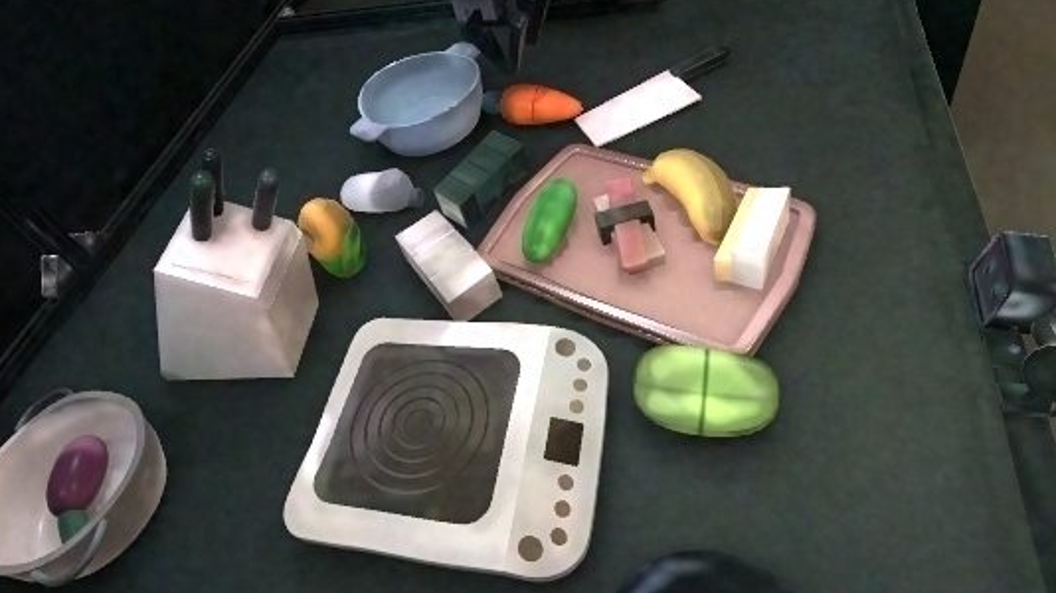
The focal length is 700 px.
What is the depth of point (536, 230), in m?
0.523
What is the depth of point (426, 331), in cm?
48.5
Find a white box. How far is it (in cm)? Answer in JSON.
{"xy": [453, 254], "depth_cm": 53.4}
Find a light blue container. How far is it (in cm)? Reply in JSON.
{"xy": [418, 103], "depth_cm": 73.9}
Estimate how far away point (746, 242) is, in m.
0.459
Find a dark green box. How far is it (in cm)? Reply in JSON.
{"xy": [483, 190], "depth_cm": 58.9}
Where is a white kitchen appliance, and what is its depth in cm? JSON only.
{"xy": [406, 433], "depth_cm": 43.1}
